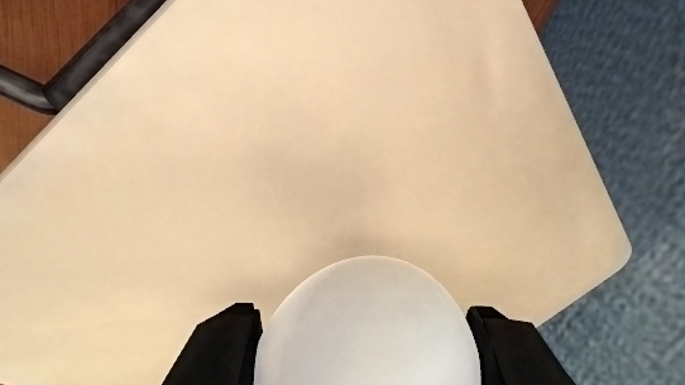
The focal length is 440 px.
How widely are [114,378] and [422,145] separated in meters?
0.101

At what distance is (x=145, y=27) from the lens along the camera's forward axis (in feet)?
0.250

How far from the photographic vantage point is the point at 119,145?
84 mm

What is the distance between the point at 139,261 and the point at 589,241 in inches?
5.11

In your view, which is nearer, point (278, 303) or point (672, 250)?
point (278, 303)

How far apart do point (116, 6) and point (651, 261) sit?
0.703 feet

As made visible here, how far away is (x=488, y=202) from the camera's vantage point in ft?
0.387

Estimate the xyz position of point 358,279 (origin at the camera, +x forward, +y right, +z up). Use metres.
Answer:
(0.071, 0.003, -0.014)

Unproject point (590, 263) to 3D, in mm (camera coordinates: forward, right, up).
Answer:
(144, 81, -23)

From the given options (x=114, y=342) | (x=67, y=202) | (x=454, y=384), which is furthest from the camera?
(x=114, y=342)

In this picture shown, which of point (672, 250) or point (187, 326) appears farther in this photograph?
point (672, 250)

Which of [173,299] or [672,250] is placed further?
[672,250]

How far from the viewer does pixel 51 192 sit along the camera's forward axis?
0.278 feet

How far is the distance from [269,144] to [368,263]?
0.034 meters

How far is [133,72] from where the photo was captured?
78 millimetres

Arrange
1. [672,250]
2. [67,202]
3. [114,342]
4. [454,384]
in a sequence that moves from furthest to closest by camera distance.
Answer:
[672,250]
[114,342]
[67,202]
[454,384]

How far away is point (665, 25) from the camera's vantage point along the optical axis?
16.9cm

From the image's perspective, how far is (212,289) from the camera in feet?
0.354

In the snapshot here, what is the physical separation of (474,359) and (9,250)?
9.3 cm

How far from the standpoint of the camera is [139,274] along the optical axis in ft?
0.328

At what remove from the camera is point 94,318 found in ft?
0.337

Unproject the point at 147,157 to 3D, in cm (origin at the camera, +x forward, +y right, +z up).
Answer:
(8.6, -3.9, 0.7)
